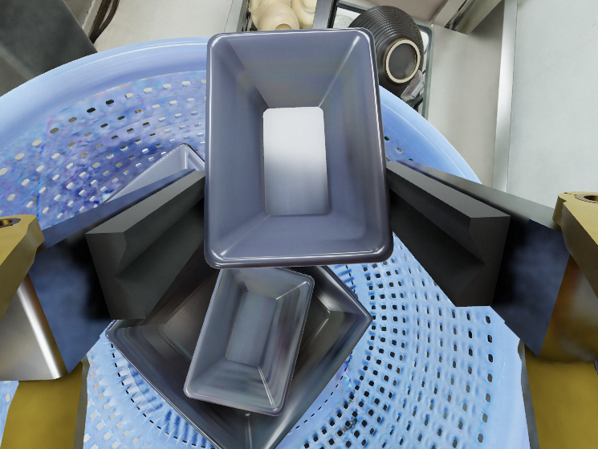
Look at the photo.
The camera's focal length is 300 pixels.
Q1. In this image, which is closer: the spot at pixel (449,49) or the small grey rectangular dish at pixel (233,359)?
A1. small grey rectangular dish at pixel (233,359)

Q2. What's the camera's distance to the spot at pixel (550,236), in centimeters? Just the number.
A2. 4.8

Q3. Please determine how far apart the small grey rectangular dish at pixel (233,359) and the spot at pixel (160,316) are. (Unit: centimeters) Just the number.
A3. 6.8

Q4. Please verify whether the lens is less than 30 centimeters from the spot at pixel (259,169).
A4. yes

